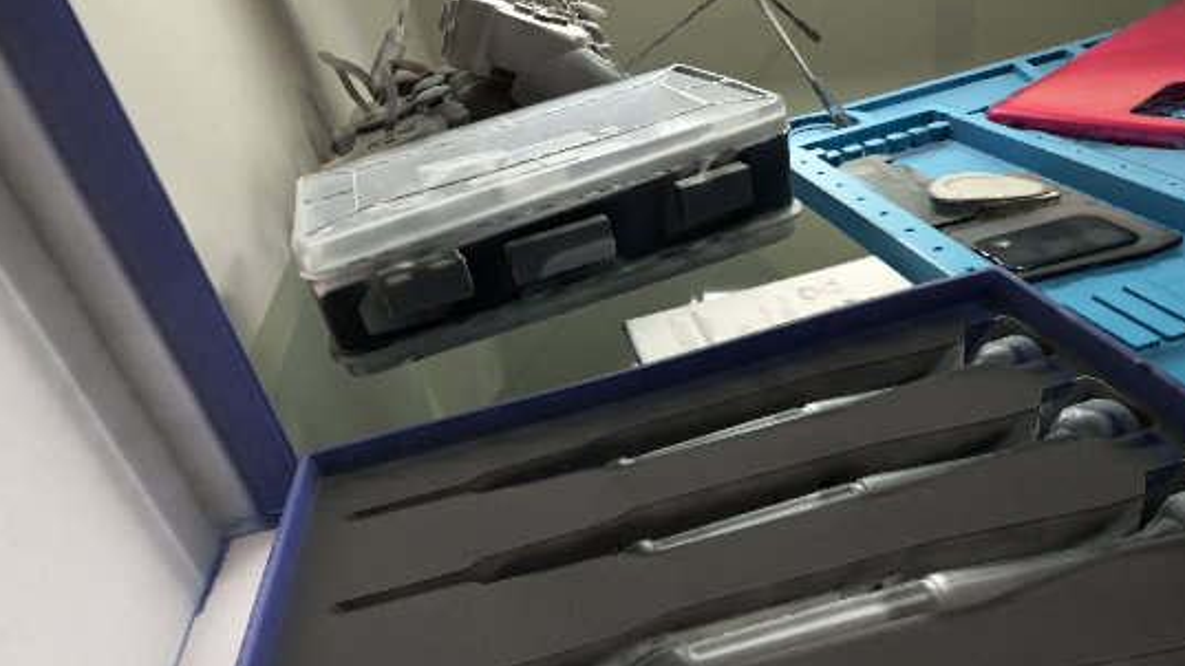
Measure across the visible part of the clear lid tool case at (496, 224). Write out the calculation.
True size ≈ 15.0 cm
Edges: (306, 284), (789, 133)
Apparent size = sqrt((789 - 306)^2 + (284 - 133)^2) = 506 px
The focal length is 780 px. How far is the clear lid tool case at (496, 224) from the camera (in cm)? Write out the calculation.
Distance from the camera = focal length * true size / apparent size = 780 * 15.0 / 506 = 23.1 cm
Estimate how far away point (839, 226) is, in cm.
25.6
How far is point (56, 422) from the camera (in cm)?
13.6
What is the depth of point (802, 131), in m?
0.335
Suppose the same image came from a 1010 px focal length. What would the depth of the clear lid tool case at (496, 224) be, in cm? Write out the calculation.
Distance from the camera = focal length * true size / apparent size = 1010 * 15.0 / 506 = 29.9 cm
